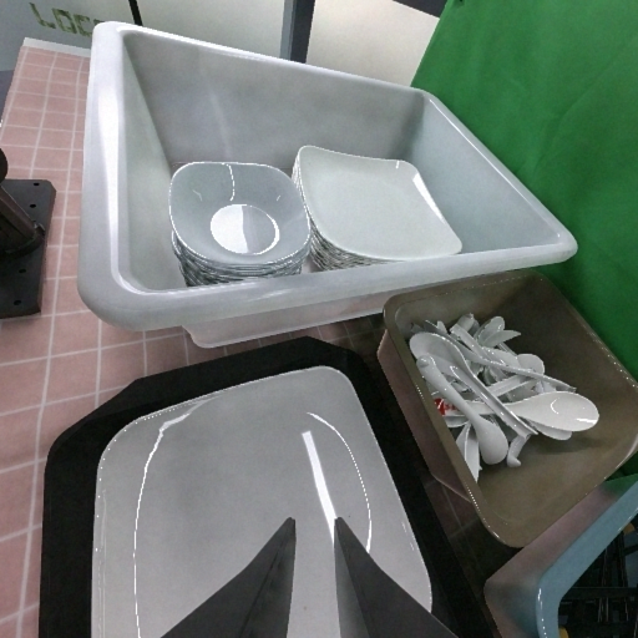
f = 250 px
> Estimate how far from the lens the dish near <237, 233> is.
I'd say 25.3 cm.
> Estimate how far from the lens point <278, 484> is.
I'd say 23.2 cm.
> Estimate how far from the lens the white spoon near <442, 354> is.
I'd say 27.6 cm.
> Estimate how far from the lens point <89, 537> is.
I'd say 19.1 cm.
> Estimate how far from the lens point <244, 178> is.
I'd say 26.4 cm.
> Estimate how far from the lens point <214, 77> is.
I'd say 34.2 cm.
